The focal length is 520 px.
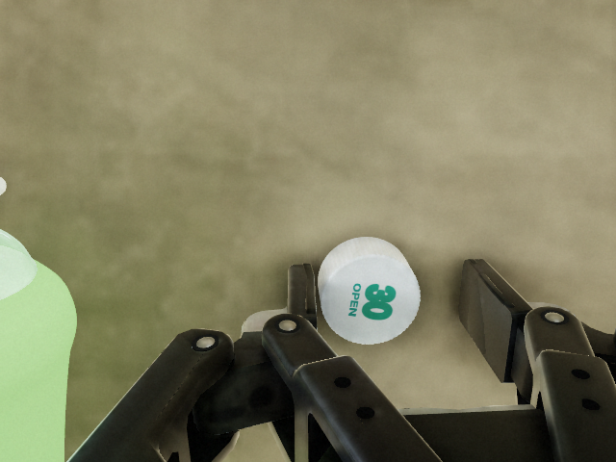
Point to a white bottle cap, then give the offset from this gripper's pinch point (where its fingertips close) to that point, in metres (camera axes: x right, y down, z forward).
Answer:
(351, 295), offset (-0.012, 0.001, -0.018)

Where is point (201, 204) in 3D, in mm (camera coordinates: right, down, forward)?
(-32, -8, 157)

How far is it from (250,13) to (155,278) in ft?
0.277

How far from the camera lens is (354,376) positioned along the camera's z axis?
0.094 metres

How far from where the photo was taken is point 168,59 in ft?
0.470

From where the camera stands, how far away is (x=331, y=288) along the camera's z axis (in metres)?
0.151

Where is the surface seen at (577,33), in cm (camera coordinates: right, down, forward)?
(7.6, -5.6, 14.6)

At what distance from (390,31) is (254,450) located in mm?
148

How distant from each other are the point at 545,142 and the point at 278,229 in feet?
0.279

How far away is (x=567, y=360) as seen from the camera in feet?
0.321

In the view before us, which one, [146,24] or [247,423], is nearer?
[247,423]

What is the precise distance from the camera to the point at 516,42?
14.6 centimetres

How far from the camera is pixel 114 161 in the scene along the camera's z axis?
0.152 metres

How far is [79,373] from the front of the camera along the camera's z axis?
17.4 cm

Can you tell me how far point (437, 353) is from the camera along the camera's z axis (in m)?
0.178

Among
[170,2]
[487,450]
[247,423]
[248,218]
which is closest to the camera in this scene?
[487,450]

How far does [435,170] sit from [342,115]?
3.3 centimetres

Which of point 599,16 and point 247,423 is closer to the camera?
point 247,423
